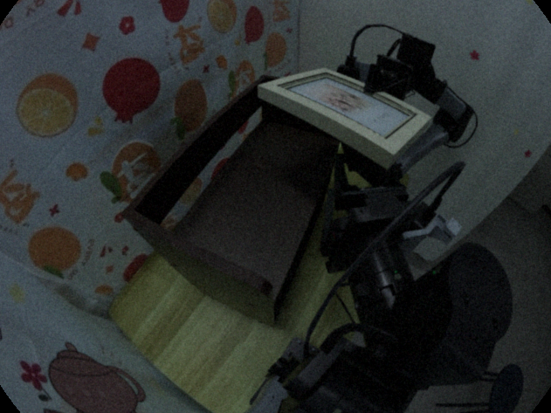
(1) Pixel <211, 223> or pixel <389, 161>: which one is farther away from the camera?
Solution: pixel <211, 223>
(2) Pixel <286, 326> or the dark brown wooden shelf at <265, 206>: which one is farther away from the camera?
Solution: pixel <286, 326>
(3) Pixel <306, 109> or pixel <315, 301>: which one is farther away from the camera?
Solution: pixel <315, 301>
(4) Pixel <170, 273> or pixel <211, 196>: which one is farther away from the camera?
Solution: pixel <170, 273>
(5) how far is the dark brown wooden shelf at <265, 206> from pixel <211, 223> in real life
Round it. Spell it out.
Solution: ten centimetres
